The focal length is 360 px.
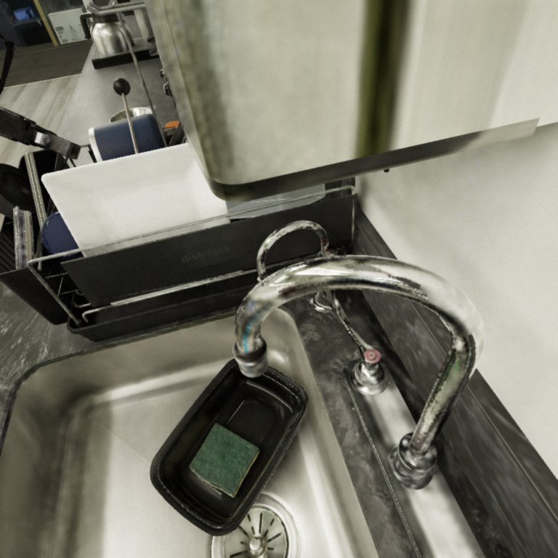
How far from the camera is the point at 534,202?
23.2 centimetres

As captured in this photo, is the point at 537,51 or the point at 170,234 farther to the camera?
the point at 170,234

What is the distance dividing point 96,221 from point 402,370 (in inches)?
16.34

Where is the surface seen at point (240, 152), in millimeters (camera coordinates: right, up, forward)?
(-17, 55, 160)

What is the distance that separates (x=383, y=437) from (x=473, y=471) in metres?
0.09

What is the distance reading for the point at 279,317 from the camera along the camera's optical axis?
0.58 meters

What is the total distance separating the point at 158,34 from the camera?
172 mm

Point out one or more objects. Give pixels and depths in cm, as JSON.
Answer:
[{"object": "faucet handle", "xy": [368, 354], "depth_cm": 40.3}, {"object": "black dish drying rack", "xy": [164, 272], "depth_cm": 46.9}, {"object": "faucet spout", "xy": [368, 276], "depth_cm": 17.1}]

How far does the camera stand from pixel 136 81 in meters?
1.34

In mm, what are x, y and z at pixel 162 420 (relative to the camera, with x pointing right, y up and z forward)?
(-190, -231, 596)

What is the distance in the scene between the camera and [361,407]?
0.41 metres

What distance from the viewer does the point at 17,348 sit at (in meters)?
0.54

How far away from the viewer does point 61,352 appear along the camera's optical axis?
0.53 meters

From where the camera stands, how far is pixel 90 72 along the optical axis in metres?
1.48

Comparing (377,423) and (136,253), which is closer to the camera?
(377,423)

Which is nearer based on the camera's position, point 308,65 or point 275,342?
point 308,65

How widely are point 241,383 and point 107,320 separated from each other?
23.5 centimetres

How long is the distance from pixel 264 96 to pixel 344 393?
0.38 meters
